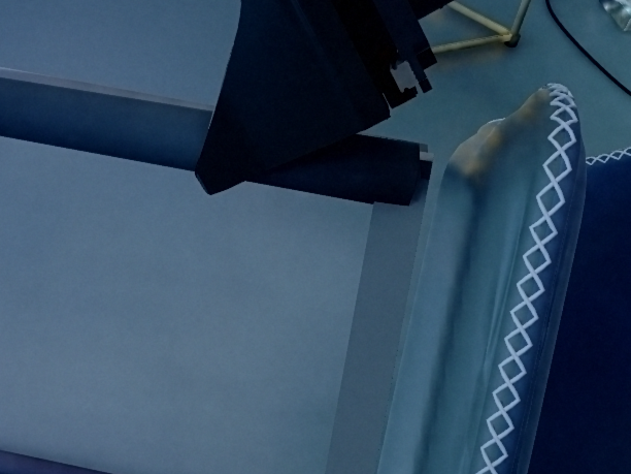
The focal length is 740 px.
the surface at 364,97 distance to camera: 25.7 centimeters
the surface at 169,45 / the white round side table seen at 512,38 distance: 53.8 centimeters
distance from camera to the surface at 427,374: 37.0 centimeters
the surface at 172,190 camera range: 91.8 centimeters
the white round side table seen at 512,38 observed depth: 117.5 centimeters
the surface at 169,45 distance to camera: 108.6 centimeters
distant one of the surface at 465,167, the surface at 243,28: the surface at 465,167
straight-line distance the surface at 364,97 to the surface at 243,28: 4.9 centimeters
